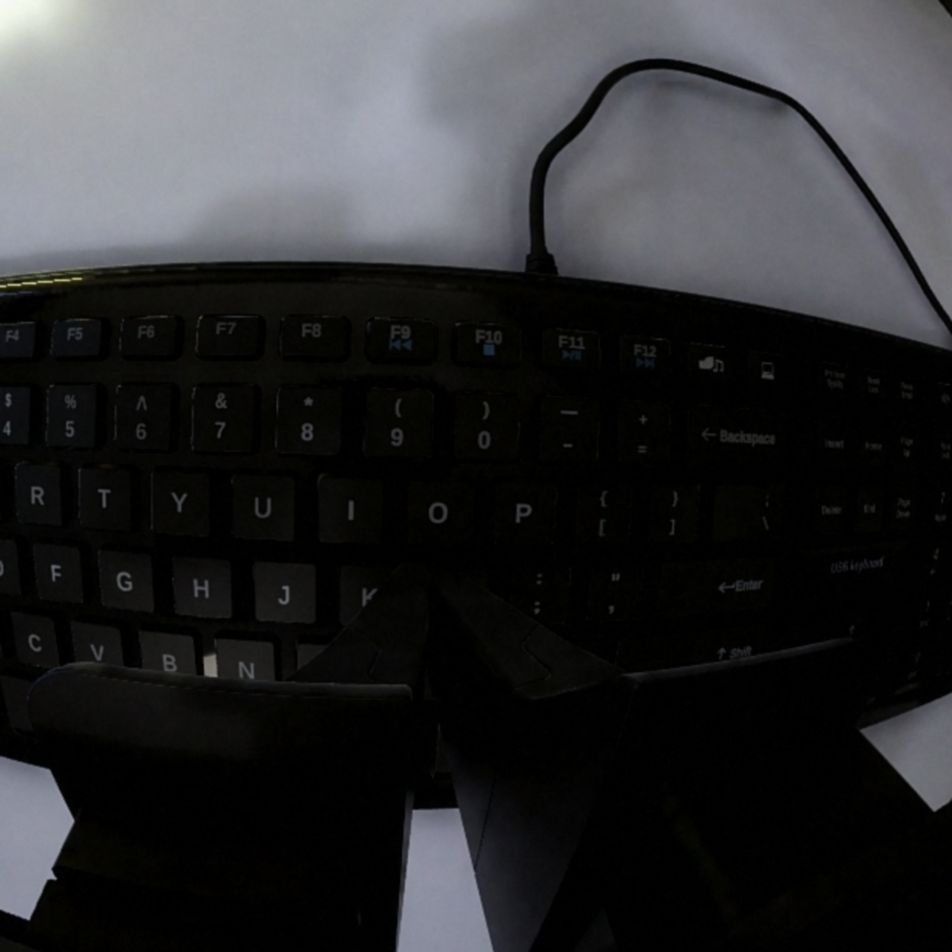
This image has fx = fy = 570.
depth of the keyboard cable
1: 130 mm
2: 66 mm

1

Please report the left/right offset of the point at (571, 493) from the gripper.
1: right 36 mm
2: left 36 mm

1

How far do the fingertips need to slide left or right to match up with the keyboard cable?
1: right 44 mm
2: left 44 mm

1

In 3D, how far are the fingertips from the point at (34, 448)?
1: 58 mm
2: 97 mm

2

